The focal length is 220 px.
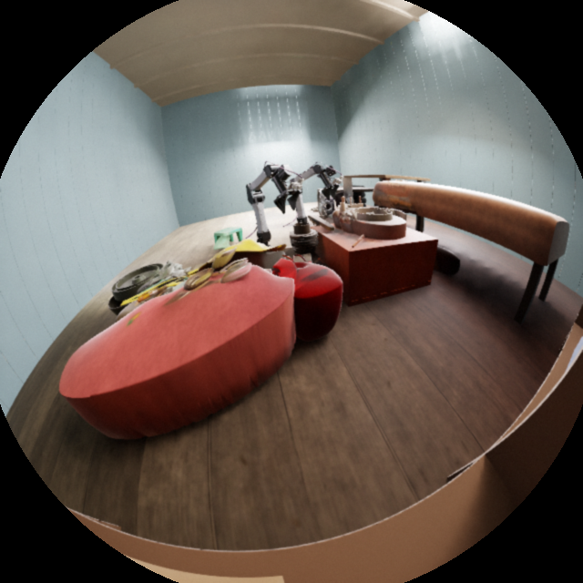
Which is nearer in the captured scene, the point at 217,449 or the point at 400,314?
the point at 217,449

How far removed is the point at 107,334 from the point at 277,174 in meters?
1.025

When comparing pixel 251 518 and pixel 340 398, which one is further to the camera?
pixel 340 398

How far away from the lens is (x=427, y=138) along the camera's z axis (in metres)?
1.593

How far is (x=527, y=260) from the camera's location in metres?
0.935

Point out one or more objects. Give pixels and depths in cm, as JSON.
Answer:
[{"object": "red bag", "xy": [311, 289], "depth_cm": 58.7}, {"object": "green low plastic stool", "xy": [219, 237], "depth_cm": 169.7}, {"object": "large pink rounded slab", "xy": [174, 339], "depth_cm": 38.2}]

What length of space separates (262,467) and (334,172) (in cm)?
162.7

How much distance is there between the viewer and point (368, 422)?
0.398m

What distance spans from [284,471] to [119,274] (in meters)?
2.175

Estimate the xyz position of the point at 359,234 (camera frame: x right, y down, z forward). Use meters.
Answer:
(0.282, -0.237, 0.845)

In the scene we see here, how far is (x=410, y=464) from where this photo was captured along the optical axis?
0.937ft

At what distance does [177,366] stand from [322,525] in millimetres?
400

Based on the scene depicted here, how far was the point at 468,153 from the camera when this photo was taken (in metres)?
1.194

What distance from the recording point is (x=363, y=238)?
0.799 m

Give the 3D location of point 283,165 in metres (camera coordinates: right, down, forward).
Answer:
(-0.039, -0.633, 0.954)

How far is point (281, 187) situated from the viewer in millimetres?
1029

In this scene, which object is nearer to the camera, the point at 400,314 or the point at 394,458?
the point at 394,458

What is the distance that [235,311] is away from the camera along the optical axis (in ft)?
1.486
